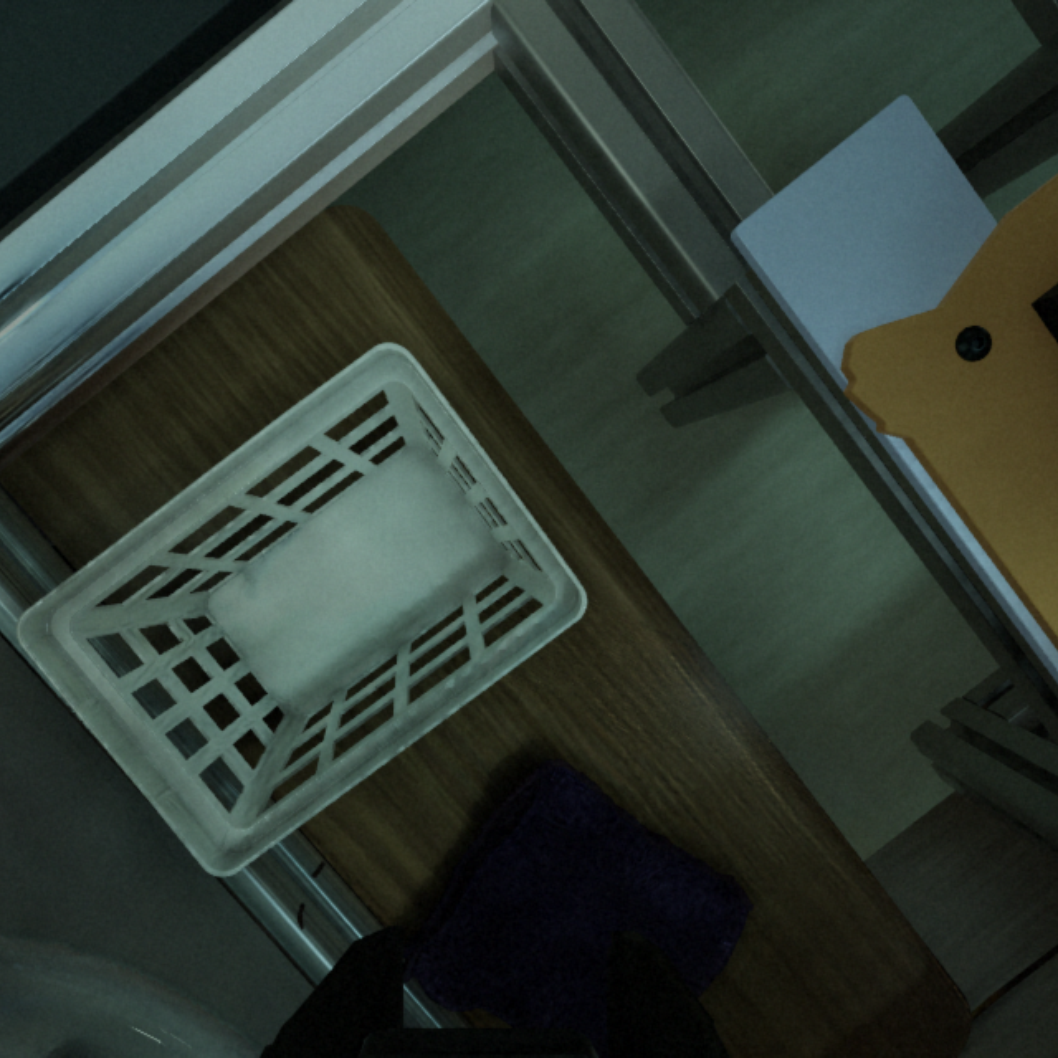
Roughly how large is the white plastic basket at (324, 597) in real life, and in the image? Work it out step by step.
Physical size ≈ 14.9 cm
Edge pixels: (112, 755), (495, 468)
Apparent size = √((495 - 112)² + (755 - 468)²) = 479 px
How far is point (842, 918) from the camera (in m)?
0.29
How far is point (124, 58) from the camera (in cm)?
37.9
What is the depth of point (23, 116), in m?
0.38
